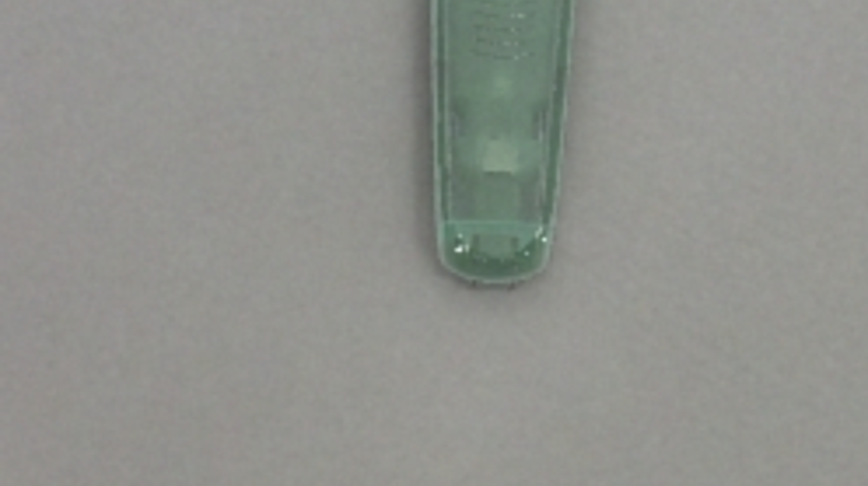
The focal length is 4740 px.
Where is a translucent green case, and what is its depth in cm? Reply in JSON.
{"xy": [474, 40], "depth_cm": 88.7}
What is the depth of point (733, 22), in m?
0.912
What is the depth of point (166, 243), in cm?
87.1
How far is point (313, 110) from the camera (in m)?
0.891
